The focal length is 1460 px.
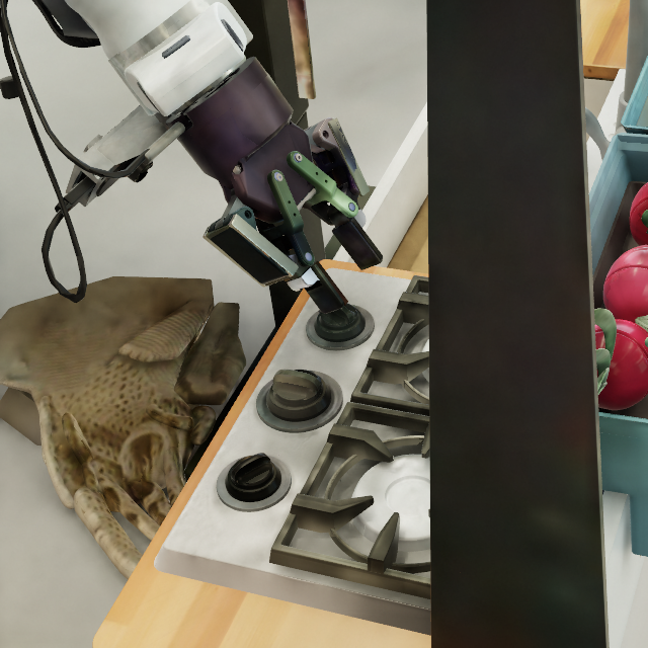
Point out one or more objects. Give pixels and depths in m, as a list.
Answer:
- stove knob [302, 395]: 0.971 m

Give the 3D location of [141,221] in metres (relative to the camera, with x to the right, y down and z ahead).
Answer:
(-0.276, -0.155, 2.206)

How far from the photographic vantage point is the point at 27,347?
6.055 feet

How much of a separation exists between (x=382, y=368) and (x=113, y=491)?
31.81 inches

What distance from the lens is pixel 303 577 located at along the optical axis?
2.860 ft

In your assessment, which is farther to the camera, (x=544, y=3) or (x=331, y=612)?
(x=331, y=612)

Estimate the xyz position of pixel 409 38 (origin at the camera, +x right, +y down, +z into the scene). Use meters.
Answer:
(0.149, -0.498, 2.551)

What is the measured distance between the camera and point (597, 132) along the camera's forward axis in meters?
1.10

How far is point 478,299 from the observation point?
0.63 meters

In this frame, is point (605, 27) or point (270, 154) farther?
point (605, 27)

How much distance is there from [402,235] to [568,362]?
0.65m

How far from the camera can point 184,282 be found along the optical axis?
188.0cm

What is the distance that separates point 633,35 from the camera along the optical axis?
1.09m

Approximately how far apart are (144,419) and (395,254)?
0.60 m

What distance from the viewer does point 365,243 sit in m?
1.03

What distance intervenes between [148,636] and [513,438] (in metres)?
0.30

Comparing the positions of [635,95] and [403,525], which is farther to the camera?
[635,95]

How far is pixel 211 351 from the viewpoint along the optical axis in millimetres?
1820
